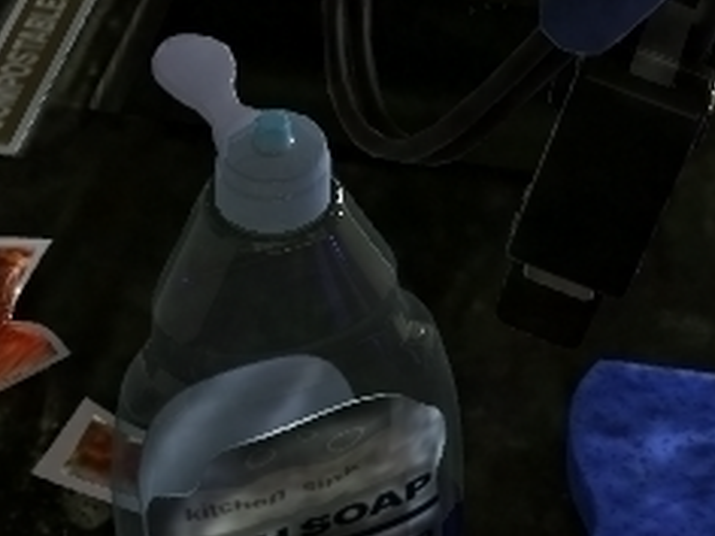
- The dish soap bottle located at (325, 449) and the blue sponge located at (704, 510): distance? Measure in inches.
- Around 7 in.
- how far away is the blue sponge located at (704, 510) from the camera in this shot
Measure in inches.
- It's about 37 in away.
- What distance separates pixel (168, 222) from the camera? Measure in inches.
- I'd estimate 43 in.
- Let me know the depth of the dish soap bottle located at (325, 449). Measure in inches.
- I'd say 32 in.
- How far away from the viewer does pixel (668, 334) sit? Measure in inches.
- It's 41 in away.
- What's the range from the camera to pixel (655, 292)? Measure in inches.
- Close to 42 in.
